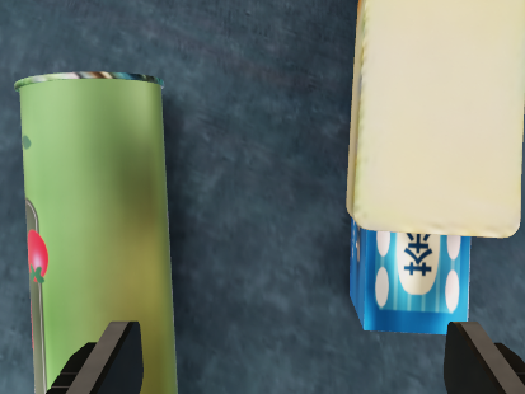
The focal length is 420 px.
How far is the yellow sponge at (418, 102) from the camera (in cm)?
17.5
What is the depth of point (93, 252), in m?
0.186
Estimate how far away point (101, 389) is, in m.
0.091
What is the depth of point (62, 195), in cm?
18.5
